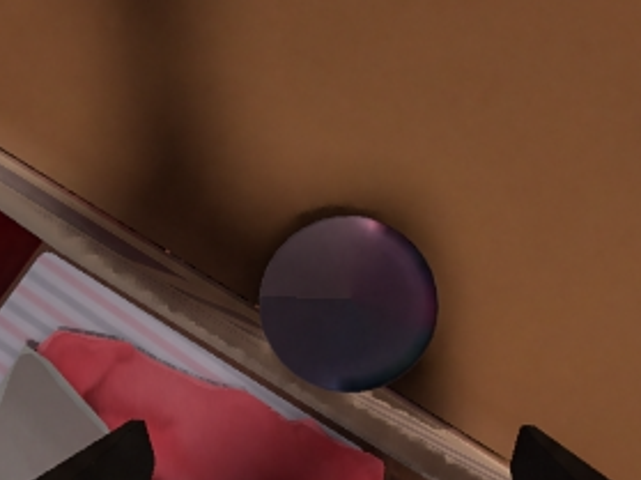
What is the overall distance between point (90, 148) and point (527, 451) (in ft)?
0.541

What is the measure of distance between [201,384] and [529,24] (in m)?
0.548

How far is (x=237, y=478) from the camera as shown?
1.858 ft

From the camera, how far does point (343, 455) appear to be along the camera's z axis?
0.572m

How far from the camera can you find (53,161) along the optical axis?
178mm

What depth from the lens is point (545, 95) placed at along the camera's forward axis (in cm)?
18.0

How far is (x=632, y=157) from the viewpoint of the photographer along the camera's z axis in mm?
171

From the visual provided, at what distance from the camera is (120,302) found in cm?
65.7

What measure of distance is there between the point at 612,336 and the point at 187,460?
556 millimetres

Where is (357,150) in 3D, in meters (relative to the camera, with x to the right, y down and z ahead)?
(0.014, -0.028, 0.175)

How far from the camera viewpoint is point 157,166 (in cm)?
17.6

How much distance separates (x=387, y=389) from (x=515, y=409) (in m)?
0.041

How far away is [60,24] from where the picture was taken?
195mm

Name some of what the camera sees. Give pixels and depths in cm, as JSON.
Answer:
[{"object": "small round disc", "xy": [359, 290], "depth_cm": 14.5}]

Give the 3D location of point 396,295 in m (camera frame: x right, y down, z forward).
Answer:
(0.023, 0.018, 0.144)
